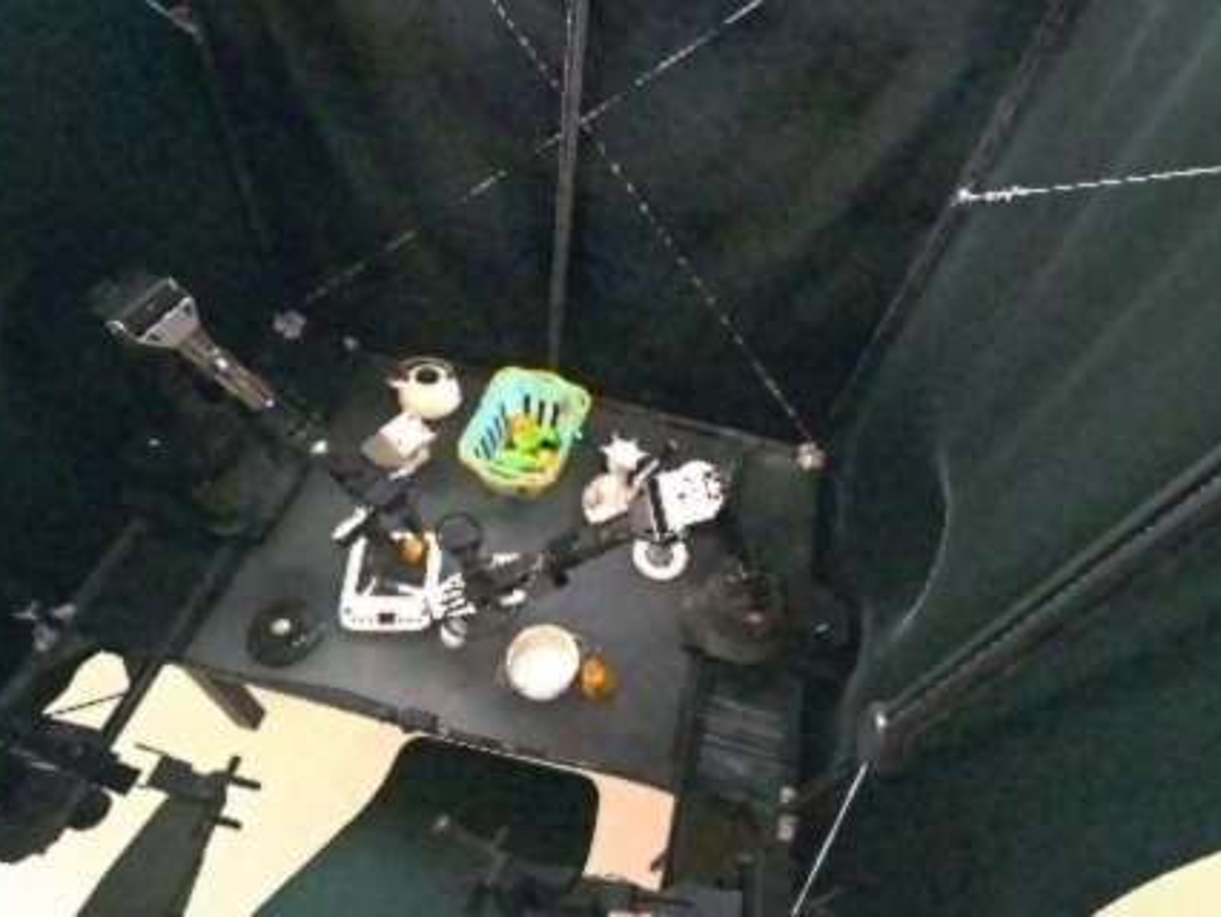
Query: Edge to edge, how wide is the toy pot located at [546, 654]?
Result: 0.4 ft
Query: How far off is the toy kettle located at [437, 399] from the toy basket located at [505, 482]?
a. 1.0 ft b. 0.5 ft
Result: a
Query: Determine the physical width of the toy basket located at [505, 482].
a. 0.6 ft b. 1.0 ft c. 0.4 ft d. 0.3 ft
Result: a
Query: How much is the distance from the toy knife block located at [402, 434] to the toy pot located at [546, 654]?
a. 1.6 ft b. 1.1 ft c. 0.8 ft
Result: a
